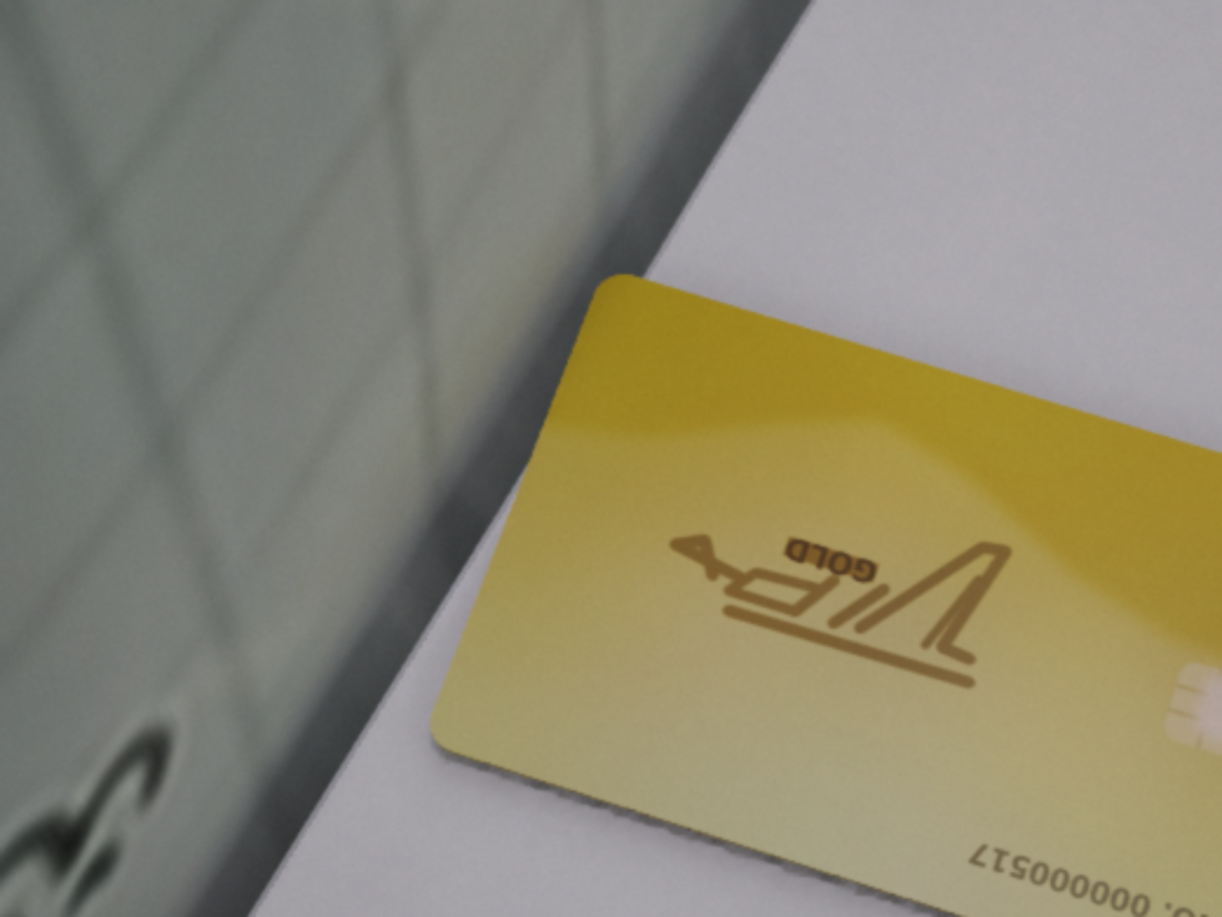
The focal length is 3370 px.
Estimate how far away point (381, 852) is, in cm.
33.2
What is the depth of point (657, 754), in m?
0.33
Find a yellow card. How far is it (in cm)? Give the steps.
Location: (845, 714)
Opposite edges: (842, 879), (999, 387)
Size in the image = sqrt((999 - 842)^2 + (879 - 387)^2) = 516 px
True size ≈ 5.4 cm
Distance = focal length * true size / size in the image = 3370 * 5.4 / 516 = 35.3 cm
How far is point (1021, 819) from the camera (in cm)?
33.0
